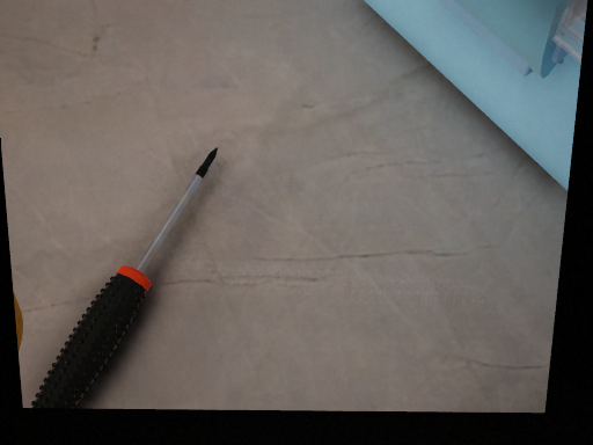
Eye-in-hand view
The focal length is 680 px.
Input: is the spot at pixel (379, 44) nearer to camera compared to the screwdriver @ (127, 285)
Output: no
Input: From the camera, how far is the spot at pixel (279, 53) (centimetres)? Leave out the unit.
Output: 24.4
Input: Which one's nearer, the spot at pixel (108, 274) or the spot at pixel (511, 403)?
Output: spot at pixel (511, 403)
